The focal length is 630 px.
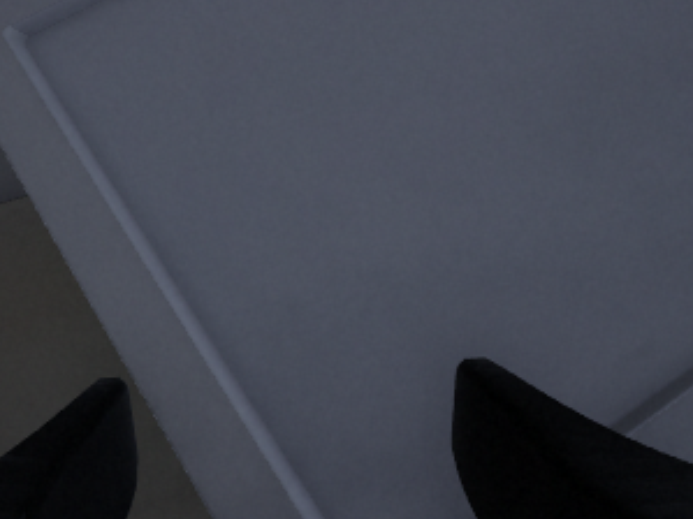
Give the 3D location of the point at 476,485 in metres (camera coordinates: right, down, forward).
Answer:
(0.023, 0.041, 0.114)

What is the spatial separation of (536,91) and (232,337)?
121 mm

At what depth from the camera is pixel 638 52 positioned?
0.705 ft

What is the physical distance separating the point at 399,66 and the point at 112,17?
9.7 centimetres

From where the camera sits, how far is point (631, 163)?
19.7 cm

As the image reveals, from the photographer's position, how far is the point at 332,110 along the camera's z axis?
0.657 feet

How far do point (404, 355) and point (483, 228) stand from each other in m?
0.045

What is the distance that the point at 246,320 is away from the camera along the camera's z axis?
0.169 m

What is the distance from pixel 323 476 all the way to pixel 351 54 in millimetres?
132

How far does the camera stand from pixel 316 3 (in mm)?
219

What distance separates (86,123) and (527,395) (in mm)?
156

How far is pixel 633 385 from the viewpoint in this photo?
16.7cm

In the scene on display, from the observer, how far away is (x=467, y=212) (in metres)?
0.187

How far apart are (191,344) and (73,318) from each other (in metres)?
0.283

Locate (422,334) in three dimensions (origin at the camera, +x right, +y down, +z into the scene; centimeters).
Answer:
(2.0, 2.0, 17.0)

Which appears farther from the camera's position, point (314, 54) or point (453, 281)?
point (314, 54)

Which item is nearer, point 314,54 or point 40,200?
point 40,200

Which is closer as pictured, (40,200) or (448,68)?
(40,200)

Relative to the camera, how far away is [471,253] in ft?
0.595

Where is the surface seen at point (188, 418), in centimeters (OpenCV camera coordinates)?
(-4.0, 4.0, 15.4)

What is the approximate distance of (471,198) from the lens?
18.9 centimetres
